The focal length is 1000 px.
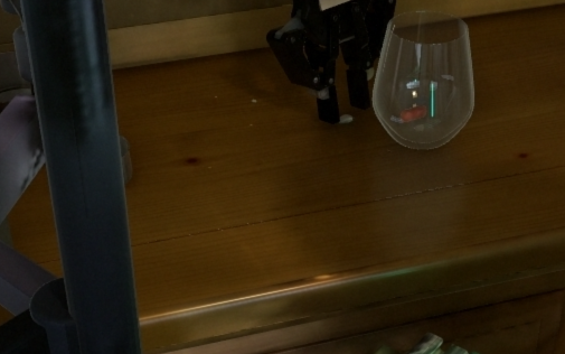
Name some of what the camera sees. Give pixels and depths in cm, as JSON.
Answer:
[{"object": "clear stemless glass", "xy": [415, 57], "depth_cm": 83.3}]

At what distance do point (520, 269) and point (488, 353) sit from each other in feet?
0.446

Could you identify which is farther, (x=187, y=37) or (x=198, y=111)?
(x=187, y=37)

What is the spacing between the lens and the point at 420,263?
0.766 m

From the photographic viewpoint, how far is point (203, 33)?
1.040 meters

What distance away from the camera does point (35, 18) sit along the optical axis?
1.268 ft

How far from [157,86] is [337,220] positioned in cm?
28.7

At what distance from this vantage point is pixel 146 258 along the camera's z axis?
0.774 meters

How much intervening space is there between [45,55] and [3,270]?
172 mm

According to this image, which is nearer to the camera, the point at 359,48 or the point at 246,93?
the point at 359,48

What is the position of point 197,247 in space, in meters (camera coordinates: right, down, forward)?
(-0.066, 0.055, 0.784)

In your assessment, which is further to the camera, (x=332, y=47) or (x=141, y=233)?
(x=332, y=47)

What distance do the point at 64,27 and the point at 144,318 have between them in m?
0.370

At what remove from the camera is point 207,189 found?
850 millimetres

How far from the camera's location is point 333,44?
2.877 feet

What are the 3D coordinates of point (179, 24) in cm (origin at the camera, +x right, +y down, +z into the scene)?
(-10.6, -15.7, 102.9)

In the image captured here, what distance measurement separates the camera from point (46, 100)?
16.00 inches

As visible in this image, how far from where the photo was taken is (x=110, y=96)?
0.416 metres
